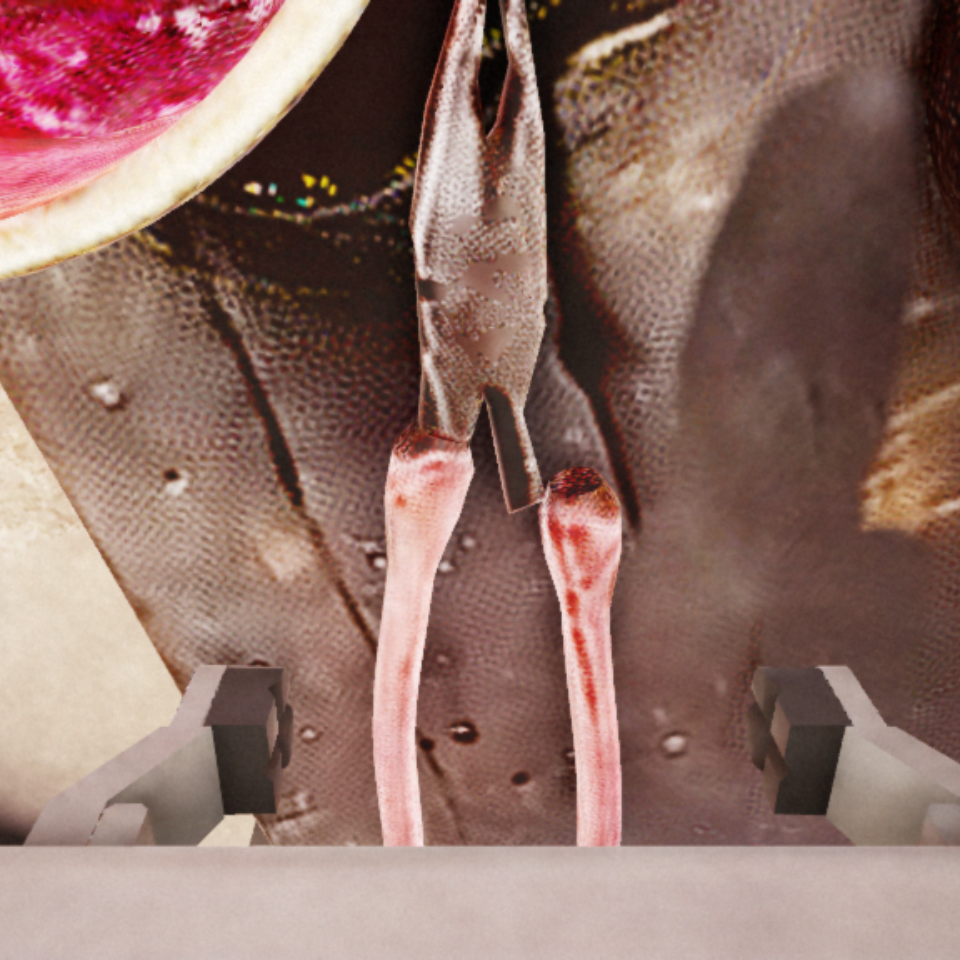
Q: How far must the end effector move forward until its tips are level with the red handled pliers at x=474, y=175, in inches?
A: about 1.8 in
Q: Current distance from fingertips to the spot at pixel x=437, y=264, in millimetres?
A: about 80 mm
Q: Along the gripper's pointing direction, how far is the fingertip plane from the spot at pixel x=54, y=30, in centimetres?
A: about 2.3 cm
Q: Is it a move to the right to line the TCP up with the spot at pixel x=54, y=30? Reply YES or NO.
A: NO
